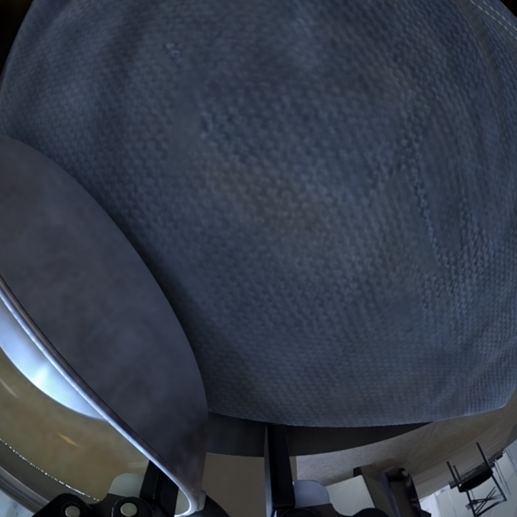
For alignment with the spot at <336, 137>, is a rightward move of the end effector required? True or false?
true

For alignment with the spot at <389, 21>, is a rightward move of the end effector required? True or false?
true

For alignment with the spot at <288, 398>, is a rightward move of the end effector required? True or false?
true

Tell me how far into the scene the spot at <336, 137> sits, measured from the camera.
83 mm

How far in front of the tool tip does the spot at <288, 398> sit along the approach axis, ignoring sideways offset?
40 mm

